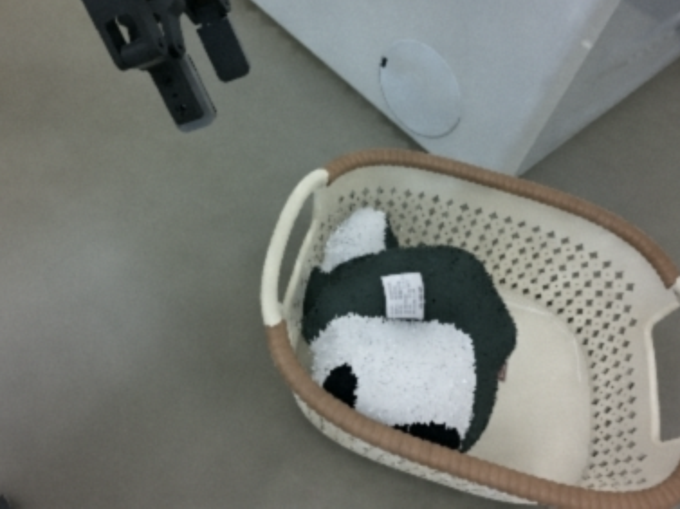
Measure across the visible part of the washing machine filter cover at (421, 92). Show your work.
True span ~ 9.9 cm
Edges: (396, 41), (443, 135)
Span in the image = sqrt((443 - 396)**2 + (135 - 41)**2) = 105 px
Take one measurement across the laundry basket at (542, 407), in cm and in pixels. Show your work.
True span ~ 23.1 cm
Edges: (453, 487), (543, 186)
Span in the image = sqrt((543 - 453)**2 + (487 - 186)**2) = 314 px
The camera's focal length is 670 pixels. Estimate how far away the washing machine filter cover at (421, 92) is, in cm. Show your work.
Distance from the camera = focal length * true span / span in the image = 670 * 9.9 / 105 = 63.2 cm
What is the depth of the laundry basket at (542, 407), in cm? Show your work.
Distance from the camera = focal length * true span / span in the image = 670 * 23.1 / 314 = 49.3 cm
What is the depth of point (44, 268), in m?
0.558
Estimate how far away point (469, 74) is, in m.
0.582
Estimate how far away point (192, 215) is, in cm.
61.0
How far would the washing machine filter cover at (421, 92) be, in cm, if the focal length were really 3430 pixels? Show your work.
Distance from the camera = focal length * true span / span in the image = 3430 * 9.9 / 105 = 323.4 cm
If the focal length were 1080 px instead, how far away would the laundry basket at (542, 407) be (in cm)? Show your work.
Distance from the camera = focal length * true span / span in the image = 1080 * 23.1 / 314 = 79.5 cm
